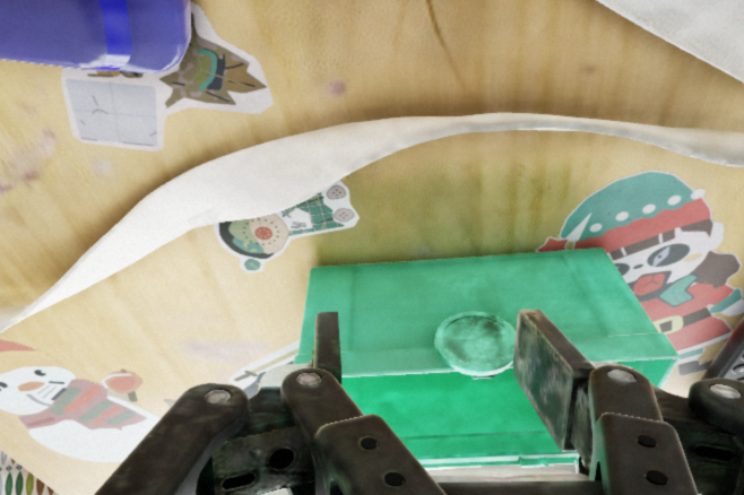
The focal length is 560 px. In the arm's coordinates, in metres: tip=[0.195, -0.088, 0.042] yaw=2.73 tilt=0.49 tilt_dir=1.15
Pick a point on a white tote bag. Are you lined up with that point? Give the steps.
White tote bag: pixel (258, 182)
Spot straight below the gripper: (402, 186)
Error right in the image ≈ -0.054 m
Error up in the image ≈ 0.016 m
Image right, in the arm's axes = (cos(yaw), sin(yaw)) = (cos(2.73), sin(2.73)) = (-0.916, 0.400)
Image up, in the arm's axes = (-sin(yaw), cos(yaw)) = (-0.400, -0.916)
Move = error right × image right + error up × image up = -0.054 × (-0.916, 0.400) + 0.016 × (-0.400, -0.916) = (0.043, -0.036) m
Target = tip + move = (0.195, -0.088) + (0.043, -0.036) = (0.238, -0.124) m
Distance to move = √(0.043² + (-0.036)²) = 0.056 m
Lined up (within 0.02 m)? 0.056 ≥ 0.02, so no
